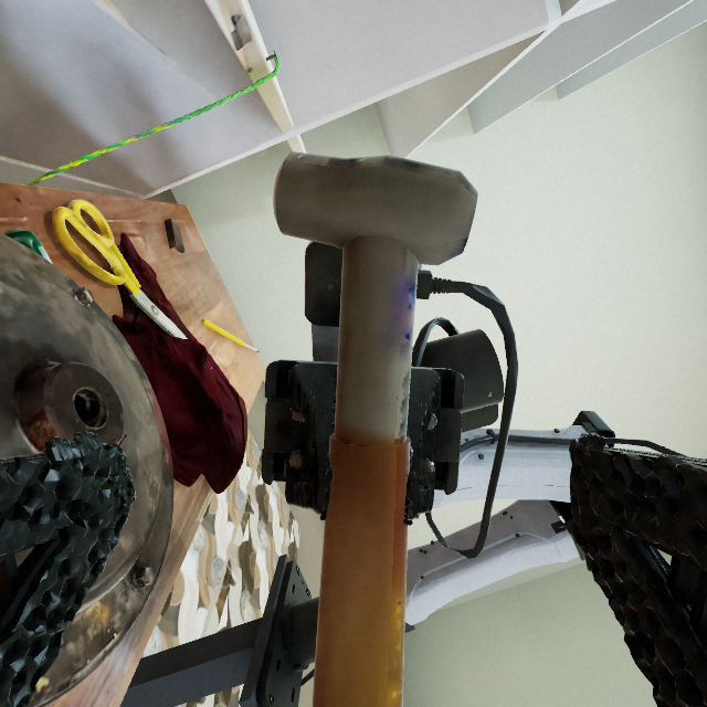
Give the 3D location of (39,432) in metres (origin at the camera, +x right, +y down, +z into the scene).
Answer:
(-0.125, 0.031, 0.167)

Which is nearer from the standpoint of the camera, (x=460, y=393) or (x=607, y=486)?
(x=607, y=486)

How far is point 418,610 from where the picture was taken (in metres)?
0.444

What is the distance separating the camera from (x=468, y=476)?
1.112 feet

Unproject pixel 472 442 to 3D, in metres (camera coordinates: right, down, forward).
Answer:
(0.097, 0.073, 0.343)

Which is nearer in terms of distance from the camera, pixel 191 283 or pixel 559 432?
pixel 559 432

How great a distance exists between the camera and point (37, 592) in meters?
0.063

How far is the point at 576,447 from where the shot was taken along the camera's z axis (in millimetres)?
82

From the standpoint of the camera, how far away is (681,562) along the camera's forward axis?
61 millimetres

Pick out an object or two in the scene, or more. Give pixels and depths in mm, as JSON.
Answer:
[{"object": "yellow handled scissors", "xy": [77, 222], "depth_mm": 384}, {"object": "yellow green wire", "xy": [167, 126], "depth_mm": 359}, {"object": "hammer", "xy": [412, 211], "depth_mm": 113}]

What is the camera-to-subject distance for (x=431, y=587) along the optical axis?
43.6cm

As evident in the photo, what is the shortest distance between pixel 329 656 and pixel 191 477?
331 millimetres

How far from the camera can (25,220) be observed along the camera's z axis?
0.337 metres

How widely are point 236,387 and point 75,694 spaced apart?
436mm

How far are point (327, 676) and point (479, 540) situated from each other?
0.207 metres

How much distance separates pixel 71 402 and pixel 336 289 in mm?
124

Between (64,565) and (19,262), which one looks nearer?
(64,565)

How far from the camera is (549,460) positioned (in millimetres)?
357
